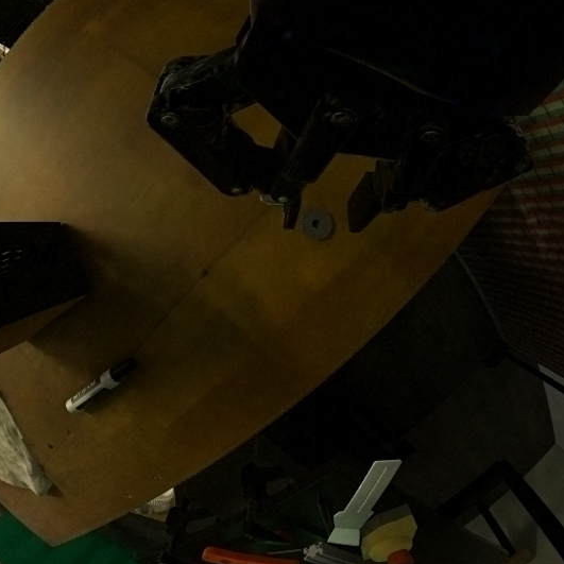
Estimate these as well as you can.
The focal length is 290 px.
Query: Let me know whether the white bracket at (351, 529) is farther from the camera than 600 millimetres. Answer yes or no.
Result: no
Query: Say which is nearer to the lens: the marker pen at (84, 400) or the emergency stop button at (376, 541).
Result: It's the marker pen.
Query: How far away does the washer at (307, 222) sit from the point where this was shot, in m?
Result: It's about 0.222 metres away.
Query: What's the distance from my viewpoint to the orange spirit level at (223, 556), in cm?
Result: 30.9 centimetres.
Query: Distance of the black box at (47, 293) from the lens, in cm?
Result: 16.9 centimetres, roughly.
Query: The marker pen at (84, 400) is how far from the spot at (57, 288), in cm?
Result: I'd say 12.9 centimetres.
